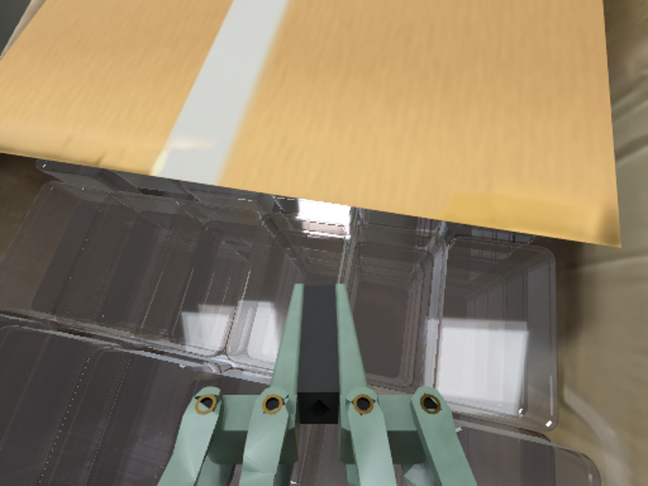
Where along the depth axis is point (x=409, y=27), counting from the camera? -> 233 mm.
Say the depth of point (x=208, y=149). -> 214 mm.
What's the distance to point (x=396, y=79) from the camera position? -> 217 mm.
